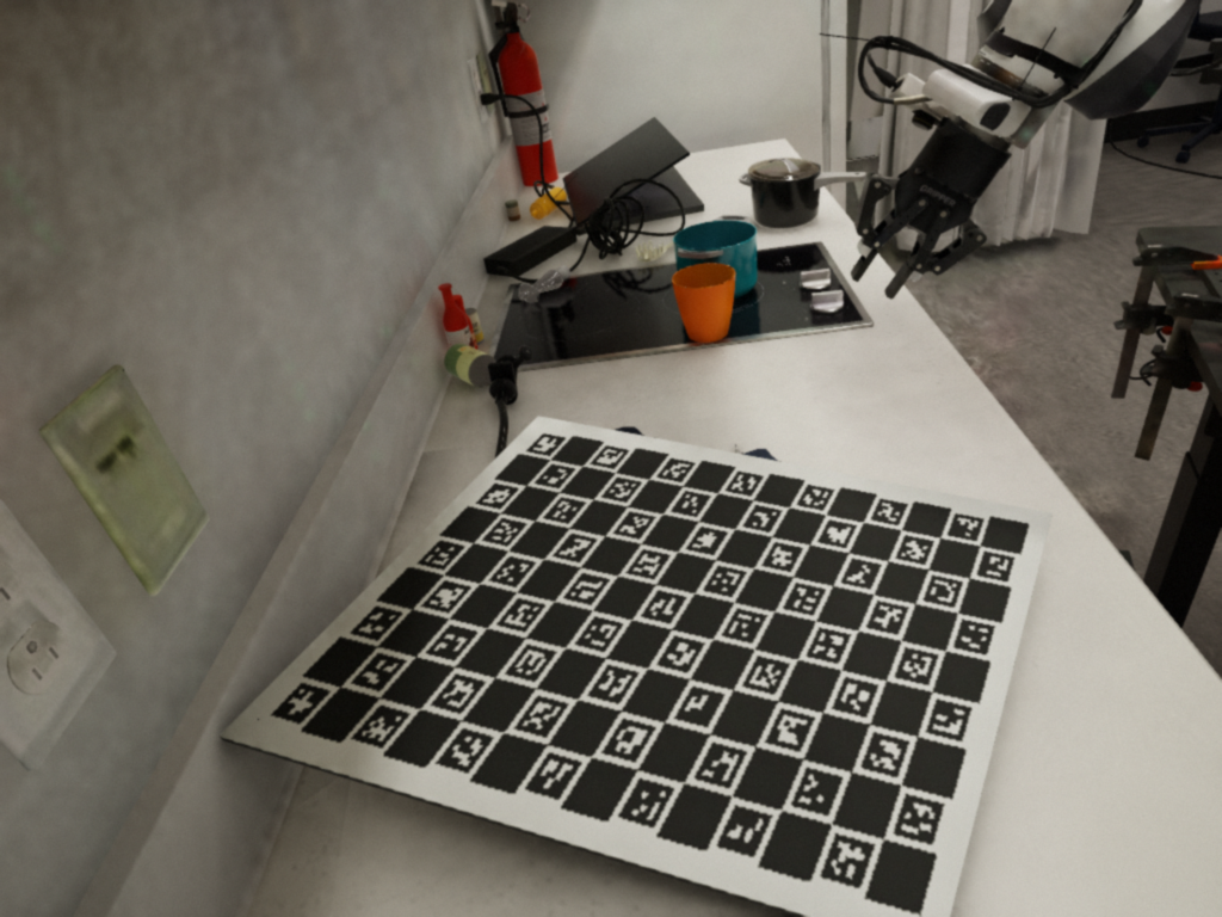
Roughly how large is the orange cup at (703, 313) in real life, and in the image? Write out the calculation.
Physical span ≈ 10.1 cm
Endpoints: (703, 264), (703, 342)
Span in the image = 342 - 264 = 78 px
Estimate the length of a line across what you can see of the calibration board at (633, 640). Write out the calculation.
Physical span ≈ 40.4 cm
Endpoints: (378, 576), (996, 733)
Span in the image = sqrt((996 - 378)^2 + (733 - 576)^2) = 638 px
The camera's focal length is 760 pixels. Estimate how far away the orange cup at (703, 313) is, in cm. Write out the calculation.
Depth = focal length * physical span / span in the image = 760 * 10.1 / 78 = 98.4 cm
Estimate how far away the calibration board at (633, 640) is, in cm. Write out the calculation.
Depth = focal length * physical span / span in the image = 760 * 40.4 / 638 = 48.1 cm
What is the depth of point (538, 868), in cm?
44.7
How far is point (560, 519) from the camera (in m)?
0.57
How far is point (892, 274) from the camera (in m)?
1.05
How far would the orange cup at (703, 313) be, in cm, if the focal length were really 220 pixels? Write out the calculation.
Depth = focal length * physical span / span in the image = 220 * 10.1 / 78 = 28.5 cm
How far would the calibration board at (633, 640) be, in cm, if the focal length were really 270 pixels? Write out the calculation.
Depth = focal length * physical span / span in the image = 270 * 40.4 / 638 = 17.1 cm
